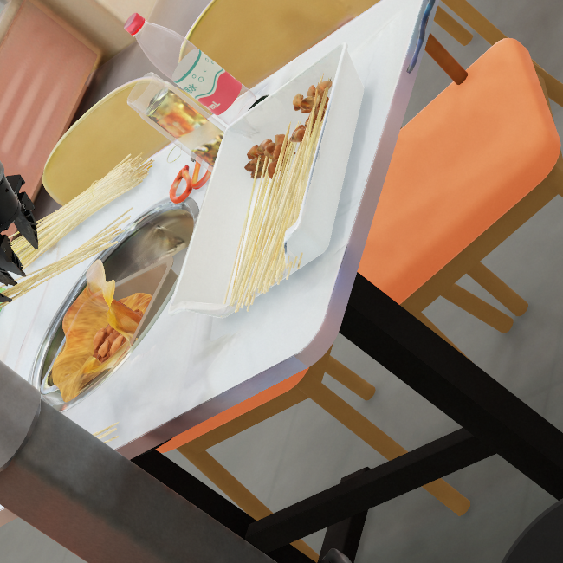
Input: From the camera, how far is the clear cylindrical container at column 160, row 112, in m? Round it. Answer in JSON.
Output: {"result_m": 3.0}
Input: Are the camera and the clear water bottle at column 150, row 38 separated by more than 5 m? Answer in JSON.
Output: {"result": false}
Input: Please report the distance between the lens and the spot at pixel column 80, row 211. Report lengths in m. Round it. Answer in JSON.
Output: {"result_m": 3.5}
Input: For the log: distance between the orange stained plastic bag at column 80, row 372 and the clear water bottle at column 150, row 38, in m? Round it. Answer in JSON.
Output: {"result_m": 0.5}
